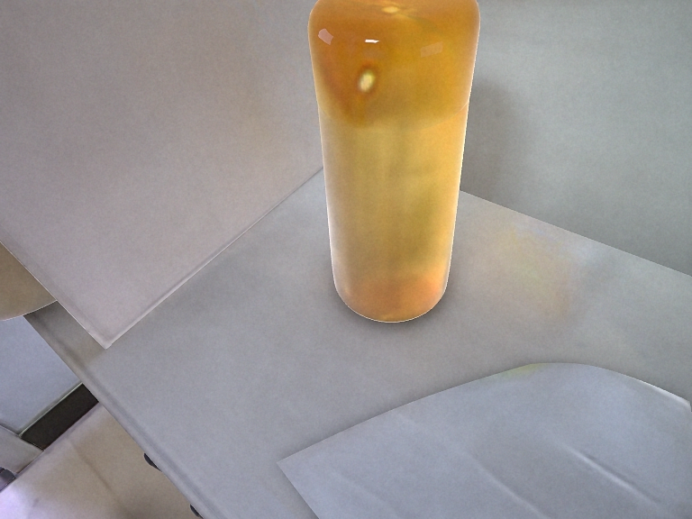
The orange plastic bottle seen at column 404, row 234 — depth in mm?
215 mm
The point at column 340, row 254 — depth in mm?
249 mm
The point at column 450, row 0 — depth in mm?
157 mm
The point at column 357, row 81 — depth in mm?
159 mm
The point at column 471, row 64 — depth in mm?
169 mm
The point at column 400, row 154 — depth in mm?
180 mm
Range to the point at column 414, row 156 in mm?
181 mm
